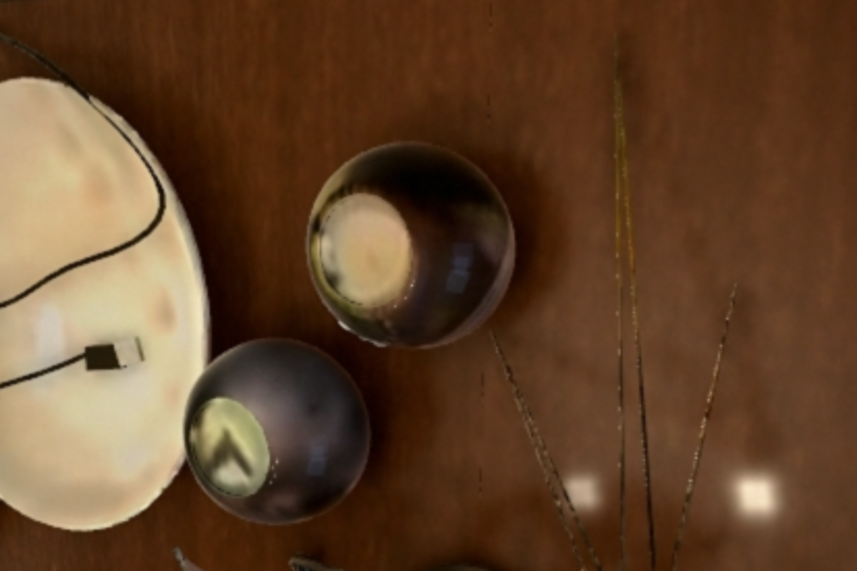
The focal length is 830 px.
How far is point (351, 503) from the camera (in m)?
0.38
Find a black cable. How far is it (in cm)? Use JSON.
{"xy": [123, 356], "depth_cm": 41.3}
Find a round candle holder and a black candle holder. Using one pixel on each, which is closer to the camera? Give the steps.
Round candle holder: at (389, 219), depth ~ 28.1 cm
Black candle holder: at (293, 445), depth ~ 31.7 cm
Comparison: 28.1 < 31.7
Answer: round candle holder
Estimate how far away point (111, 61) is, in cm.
40.6
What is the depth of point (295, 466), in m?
0.32
